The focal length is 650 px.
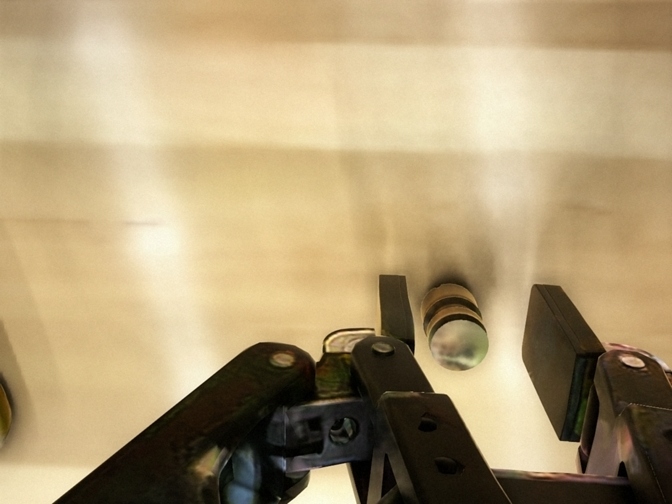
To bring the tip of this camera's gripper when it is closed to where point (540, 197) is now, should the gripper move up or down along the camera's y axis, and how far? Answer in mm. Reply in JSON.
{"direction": "up", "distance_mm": 30}

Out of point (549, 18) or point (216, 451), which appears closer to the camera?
point (216, 451)

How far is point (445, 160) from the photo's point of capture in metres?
0.169

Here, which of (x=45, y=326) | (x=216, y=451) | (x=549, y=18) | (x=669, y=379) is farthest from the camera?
(x=45, y=326)

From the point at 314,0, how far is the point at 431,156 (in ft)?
0.158

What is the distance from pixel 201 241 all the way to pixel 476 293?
0.255 ft

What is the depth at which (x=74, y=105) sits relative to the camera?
0.168m

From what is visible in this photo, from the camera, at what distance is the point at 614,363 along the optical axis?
121 millimetres

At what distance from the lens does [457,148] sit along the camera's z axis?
0.552 ft

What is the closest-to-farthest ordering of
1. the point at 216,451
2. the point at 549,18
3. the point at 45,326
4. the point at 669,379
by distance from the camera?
1. the point at 216,451
2. the point at 669,379
3. the point at 549,18
4. the point at 45,326

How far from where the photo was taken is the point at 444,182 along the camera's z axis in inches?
6.75

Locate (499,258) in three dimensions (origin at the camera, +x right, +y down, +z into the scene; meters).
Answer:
(0.045, 0.002, 0.178)

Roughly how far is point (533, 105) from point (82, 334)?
140 mm

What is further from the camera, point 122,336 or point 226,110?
point 122,336

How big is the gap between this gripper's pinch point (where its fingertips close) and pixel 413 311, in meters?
0.019

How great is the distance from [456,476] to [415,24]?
112 mm

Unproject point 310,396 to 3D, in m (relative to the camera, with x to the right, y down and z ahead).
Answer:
(-0.005, 0.026, 0.117)

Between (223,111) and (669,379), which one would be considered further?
(223,111)

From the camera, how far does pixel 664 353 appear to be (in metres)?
0.187

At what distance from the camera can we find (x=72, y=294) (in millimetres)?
187

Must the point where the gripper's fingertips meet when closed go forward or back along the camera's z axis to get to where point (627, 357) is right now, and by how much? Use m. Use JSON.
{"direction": "back", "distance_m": 0.046}

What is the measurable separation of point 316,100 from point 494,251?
0.206ft

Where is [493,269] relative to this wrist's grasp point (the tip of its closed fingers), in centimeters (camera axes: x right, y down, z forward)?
(1.0, -1.1, 1.1)

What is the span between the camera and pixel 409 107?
165 mm

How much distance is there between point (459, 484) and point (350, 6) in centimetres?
11.6

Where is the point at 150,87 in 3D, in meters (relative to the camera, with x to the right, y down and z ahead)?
(-0.047, -0.042, 0.165)

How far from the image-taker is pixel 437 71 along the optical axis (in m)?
0.162
